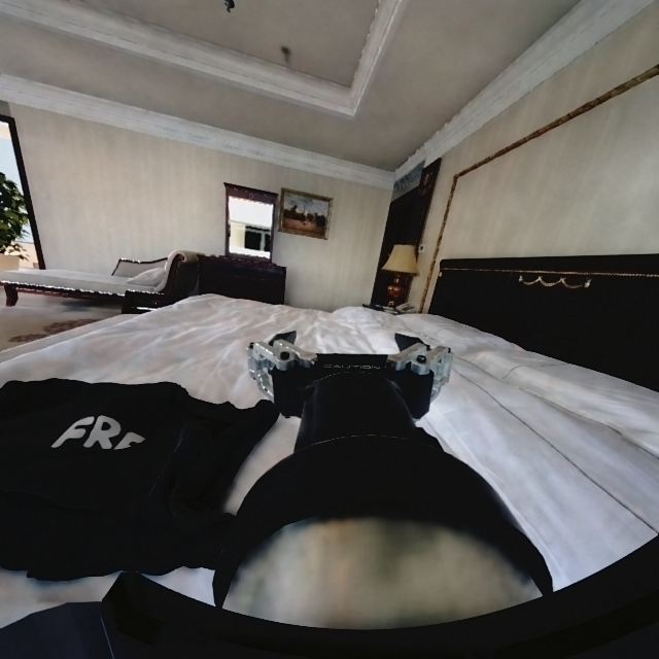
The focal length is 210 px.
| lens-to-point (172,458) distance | 305 millimeters |
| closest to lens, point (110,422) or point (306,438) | point (306,438) |
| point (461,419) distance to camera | 502 millimeters |
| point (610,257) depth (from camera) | 979 millimeters |
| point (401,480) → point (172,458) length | 392 millimeters |
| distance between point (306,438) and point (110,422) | 475 millimeters |
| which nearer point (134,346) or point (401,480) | point (401,480) |
